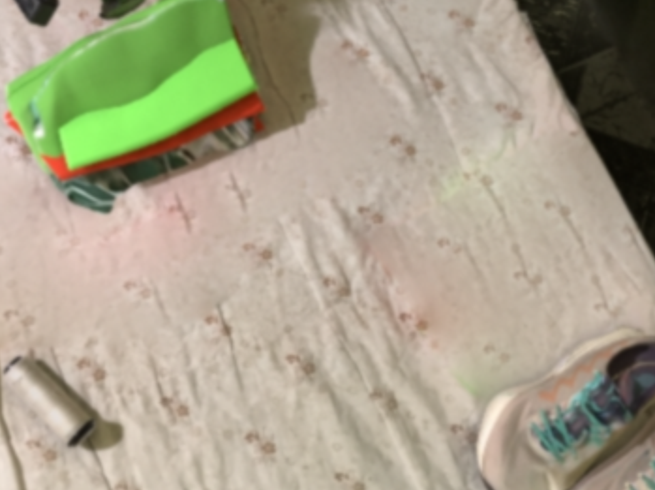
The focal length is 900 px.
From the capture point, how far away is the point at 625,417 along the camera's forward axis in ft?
3.480

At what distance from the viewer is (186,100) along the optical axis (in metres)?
1.099

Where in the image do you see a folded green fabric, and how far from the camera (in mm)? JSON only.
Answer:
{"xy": [160, 51], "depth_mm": 1073}

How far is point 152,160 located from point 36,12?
0.827 feet

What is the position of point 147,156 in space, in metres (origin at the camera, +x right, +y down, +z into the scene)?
(-0.227, -0.112, 1.109)

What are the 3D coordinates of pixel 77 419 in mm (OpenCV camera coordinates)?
(-291, 201, 1043)

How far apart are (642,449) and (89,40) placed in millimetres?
820

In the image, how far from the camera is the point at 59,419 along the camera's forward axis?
3.410 feet

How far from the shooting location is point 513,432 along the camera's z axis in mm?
1109

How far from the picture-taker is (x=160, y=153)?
43.84 inches

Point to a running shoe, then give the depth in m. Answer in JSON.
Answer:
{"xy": [530, 419], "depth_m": 1.109}

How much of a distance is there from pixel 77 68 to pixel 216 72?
0.172 m

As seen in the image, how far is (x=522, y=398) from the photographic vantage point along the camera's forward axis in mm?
1130

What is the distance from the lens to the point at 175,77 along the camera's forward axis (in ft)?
3.592

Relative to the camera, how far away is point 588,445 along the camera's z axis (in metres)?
1.085
